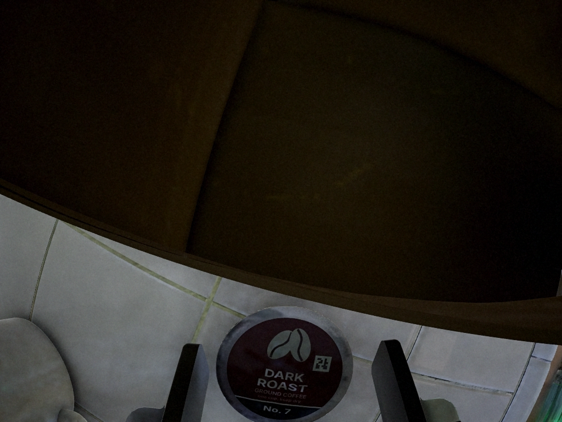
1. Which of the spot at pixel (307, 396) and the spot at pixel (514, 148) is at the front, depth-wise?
The spot at pixel (307, 396)
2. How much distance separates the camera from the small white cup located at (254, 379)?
91 millimetres
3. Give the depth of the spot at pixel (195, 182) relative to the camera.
133 millimetres
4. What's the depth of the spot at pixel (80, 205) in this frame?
54 millimetres
